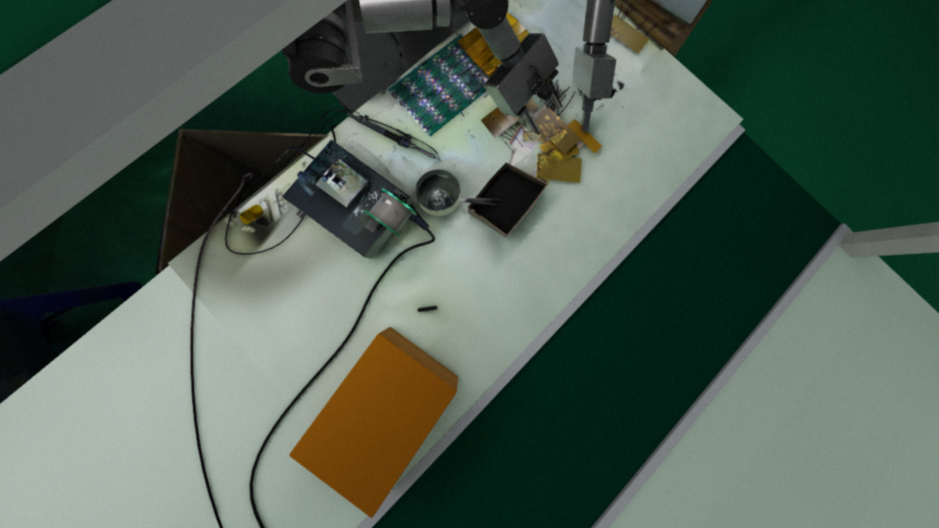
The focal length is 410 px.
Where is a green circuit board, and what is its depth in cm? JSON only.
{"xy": [439, 108], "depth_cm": 89.7}
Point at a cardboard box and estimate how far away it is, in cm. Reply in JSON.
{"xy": [504, 216], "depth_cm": 83.7}
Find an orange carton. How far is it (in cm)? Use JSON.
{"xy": [399, 410], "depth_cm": 68.5}
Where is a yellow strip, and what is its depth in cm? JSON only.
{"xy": [545, 124], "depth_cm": 89.7}
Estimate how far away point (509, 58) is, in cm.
75.3
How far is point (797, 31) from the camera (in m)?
1.941
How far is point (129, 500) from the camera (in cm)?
72.6
